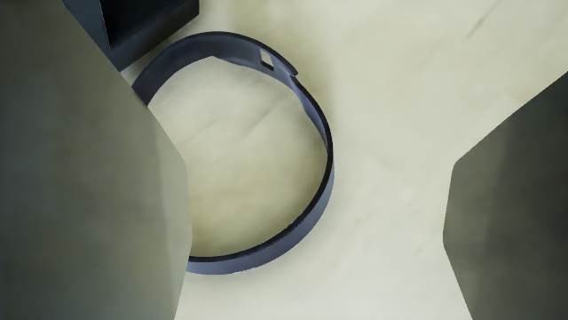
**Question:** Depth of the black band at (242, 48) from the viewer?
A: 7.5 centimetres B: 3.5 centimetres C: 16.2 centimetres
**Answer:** C

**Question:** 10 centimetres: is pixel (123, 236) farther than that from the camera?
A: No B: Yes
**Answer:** A

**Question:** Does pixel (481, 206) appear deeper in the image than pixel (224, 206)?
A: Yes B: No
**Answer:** B

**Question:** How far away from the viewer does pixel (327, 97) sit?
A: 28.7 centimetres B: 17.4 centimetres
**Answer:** B

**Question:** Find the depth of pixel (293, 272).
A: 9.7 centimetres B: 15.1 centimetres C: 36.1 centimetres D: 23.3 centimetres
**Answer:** B

